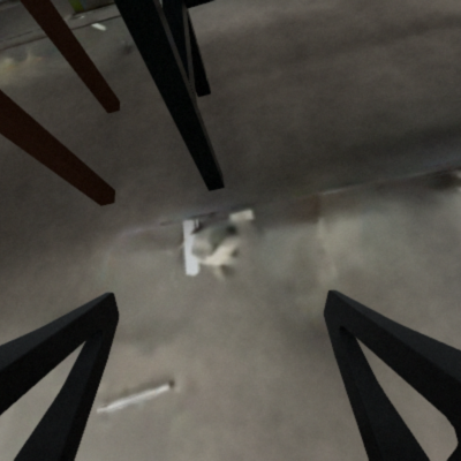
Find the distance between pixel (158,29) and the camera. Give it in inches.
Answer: The camera is 11.9 in from pixel (158,29).
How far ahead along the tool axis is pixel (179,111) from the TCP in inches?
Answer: Approx. 14.4 in.
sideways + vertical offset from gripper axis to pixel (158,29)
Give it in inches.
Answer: The sideways and vertical offset from the gripper's axis to pixel (158,29) is 2.9 in left and 6.0 in up.
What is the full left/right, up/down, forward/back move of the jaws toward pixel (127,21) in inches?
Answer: 4.1 in left, 6.2 in up and 11.1 in forward in the gripper frame.
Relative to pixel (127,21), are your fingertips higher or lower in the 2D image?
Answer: In the 2D image, the fingertips appear lower than pixel (127,21).
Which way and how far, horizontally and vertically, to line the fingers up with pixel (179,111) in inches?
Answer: Translate 2.7 in left and 2.5 in up.
